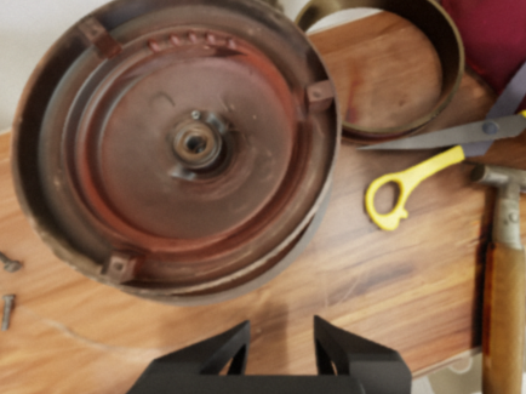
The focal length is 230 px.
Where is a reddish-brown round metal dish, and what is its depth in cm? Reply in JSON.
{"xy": [176, 228], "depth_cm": 18.3}
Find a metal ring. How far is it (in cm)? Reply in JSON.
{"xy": [426, 10], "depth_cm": 24.5}
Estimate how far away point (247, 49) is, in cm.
19.7
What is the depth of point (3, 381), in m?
0.205
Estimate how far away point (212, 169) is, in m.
0.200
